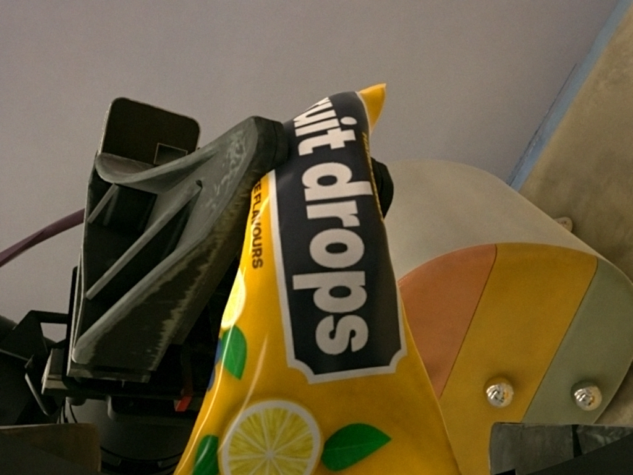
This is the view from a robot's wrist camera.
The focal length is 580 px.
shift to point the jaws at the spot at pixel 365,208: Right: 0.014 m, then up: 0.042 m.
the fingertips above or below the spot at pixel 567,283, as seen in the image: Below.
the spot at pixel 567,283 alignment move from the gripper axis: Right: 0.177 m, then down: 0.114 m.
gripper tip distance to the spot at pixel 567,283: 0.326 m.
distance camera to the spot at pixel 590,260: 0.396 m.
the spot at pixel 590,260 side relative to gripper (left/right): Right.
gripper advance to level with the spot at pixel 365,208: 0.011 m.
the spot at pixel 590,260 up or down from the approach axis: Down.
